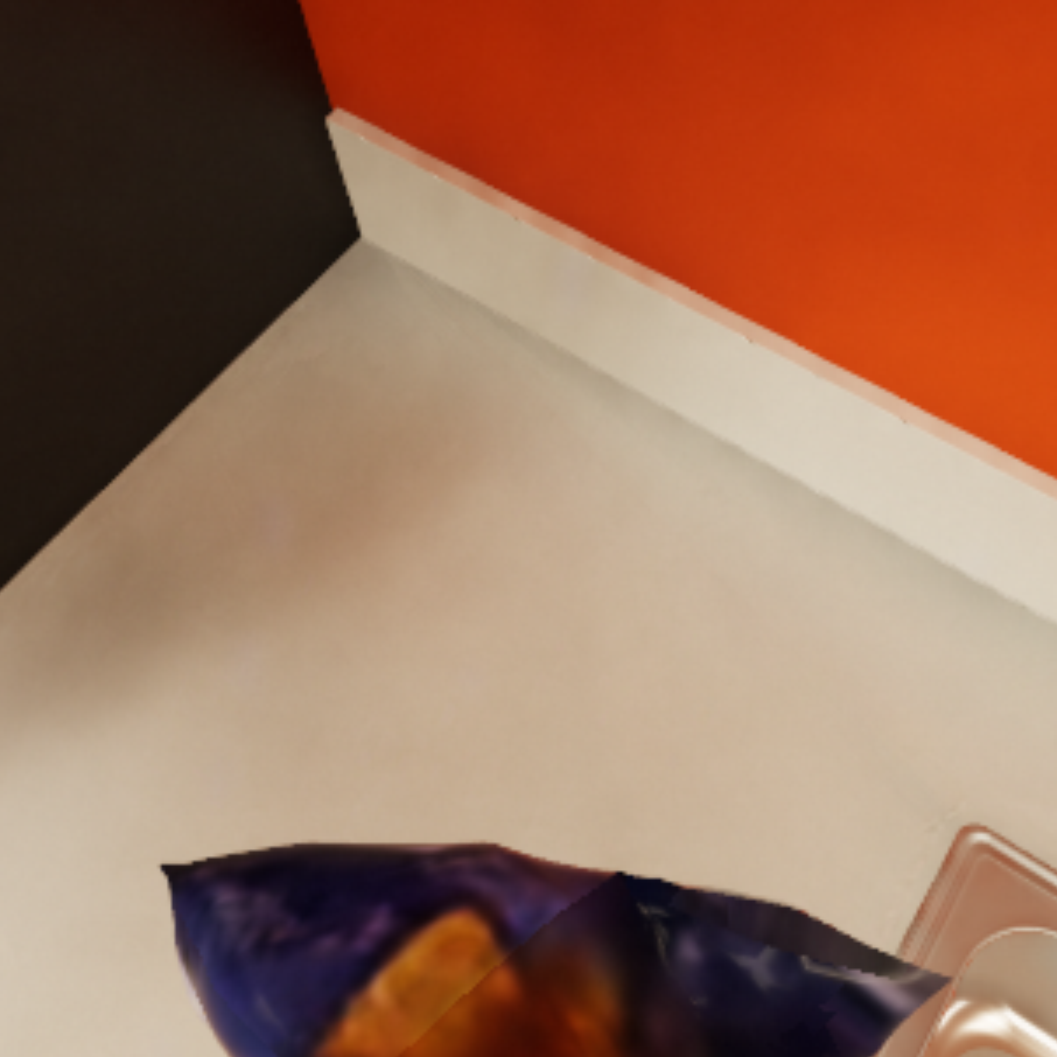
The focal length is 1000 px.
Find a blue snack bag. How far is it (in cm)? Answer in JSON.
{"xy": [631, 1023], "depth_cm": 14.8}
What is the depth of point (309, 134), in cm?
60.6
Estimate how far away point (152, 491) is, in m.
0.608
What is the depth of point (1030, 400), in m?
0.463
